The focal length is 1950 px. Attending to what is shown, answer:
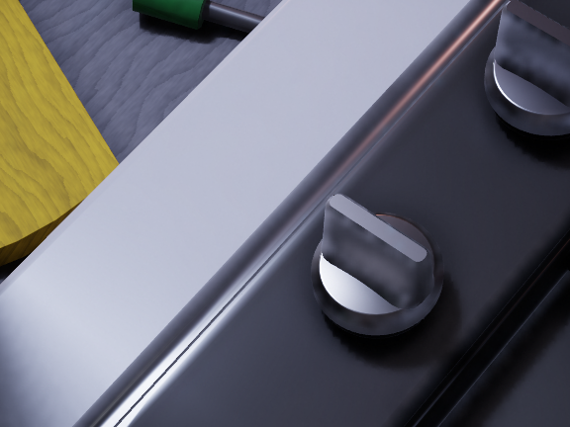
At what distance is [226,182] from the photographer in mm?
566

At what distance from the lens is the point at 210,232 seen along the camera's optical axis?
0.56 metres

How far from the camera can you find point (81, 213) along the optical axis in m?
0.56

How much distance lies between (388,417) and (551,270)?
0.06 m

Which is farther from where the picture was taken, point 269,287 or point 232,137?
point 232,137

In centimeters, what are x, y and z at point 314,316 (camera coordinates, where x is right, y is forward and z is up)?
(0.8, 52.3, -2.8)

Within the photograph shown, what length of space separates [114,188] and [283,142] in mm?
51

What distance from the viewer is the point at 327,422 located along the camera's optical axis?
1.670 feet

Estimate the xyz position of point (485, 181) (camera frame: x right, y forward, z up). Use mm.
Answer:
(56, 546, 9)

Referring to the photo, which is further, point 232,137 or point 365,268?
point 232,137

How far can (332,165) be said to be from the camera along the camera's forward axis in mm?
559

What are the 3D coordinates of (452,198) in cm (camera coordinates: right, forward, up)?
(4.7, 54.3, 0.4)

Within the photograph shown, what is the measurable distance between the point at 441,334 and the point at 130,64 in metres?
0.23

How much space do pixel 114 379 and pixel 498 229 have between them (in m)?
0.11

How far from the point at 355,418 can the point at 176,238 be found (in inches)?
3.23

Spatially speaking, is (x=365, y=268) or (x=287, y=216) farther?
(x=287, y=216)

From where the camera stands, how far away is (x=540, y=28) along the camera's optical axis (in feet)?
1.75

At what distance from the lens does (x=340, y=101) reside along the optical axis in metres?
0.58

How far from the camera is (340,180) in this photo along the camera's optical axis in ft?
1.82

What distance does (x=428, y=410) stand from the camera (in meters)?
0.51

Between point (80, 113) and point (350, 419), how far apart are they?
219 millimetres
